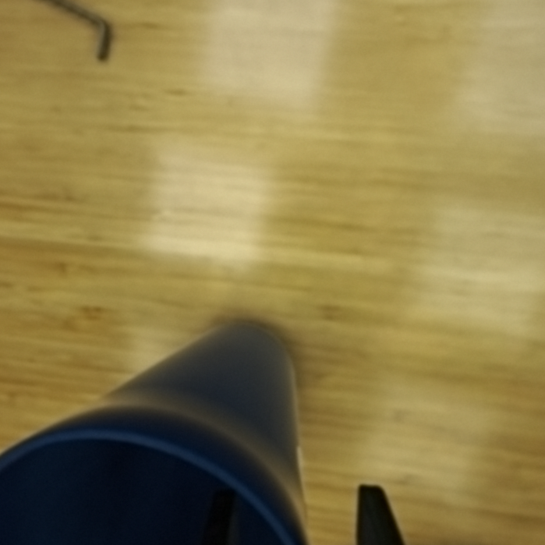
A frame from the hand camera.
Tell me how far into the scene pixel (76,489) sits, measured from the camera. Roughly is fine. Spell it out. Answer: Eleven centimetres
please estimate depth for pixel (175,536)
Roughly is fine. Spell it out. Answer: Twelve centimetres
Where along the depth axis is pixel (401,530), counting from the camera? Roughly is fine. Spell it out. Answer: Nineteen centimetres
the depth at pixel (3,538)? Roughly is fine. Spell it out. Answer: Nine centimetres
Please report the distance between the lens and pixel (468,469). Roughly is fine. Spell it out. Answer: Eighteen centimetres
Which has the larger depth value, pixel (539,21) or pixel (394,447)? Answer: Pixel (394,447)
What is the true 3D distance from pixel (76,489) to pixel (539,21)? Roughly is fine. Spell it out. Answer: Twenty-six centimetres
